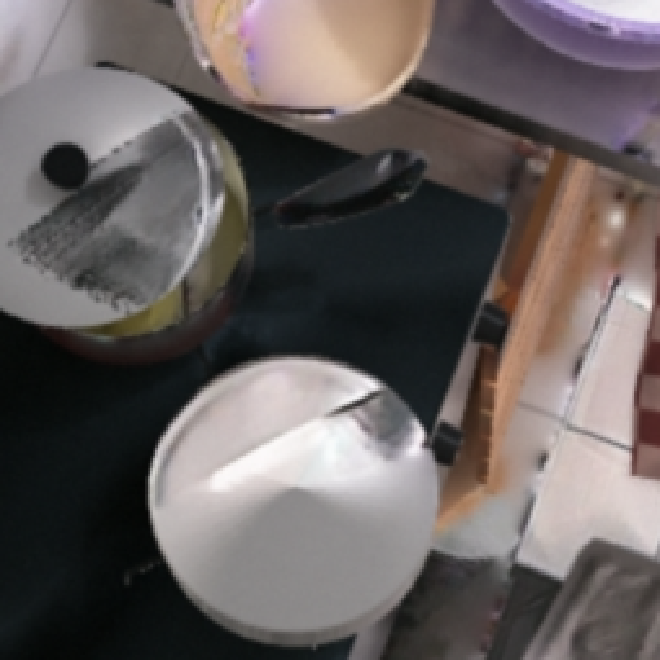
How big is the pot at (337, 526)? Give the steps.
Actual span ≈ 20.5 cm
Edges: (231, 367), (362, 629)
Apparent span = √((362 − 231)² + (629 − 367)²) = 293 px
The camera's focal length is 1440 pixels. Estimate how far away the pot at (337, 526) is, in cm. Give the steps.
Depth = focal length × actual span / apparent span = 1440 × 20.5 / 293 = 100.8 cm
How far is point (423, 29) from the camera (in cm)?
110.0
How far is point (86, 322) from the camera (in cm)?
98.2
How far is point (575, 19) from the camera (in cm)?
99.0
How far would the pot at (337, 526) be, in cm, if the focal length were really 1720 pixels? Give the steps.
Depth = focal length × actual span / apparent span = 1720 × 20.5 / 293 = 120.3 cm
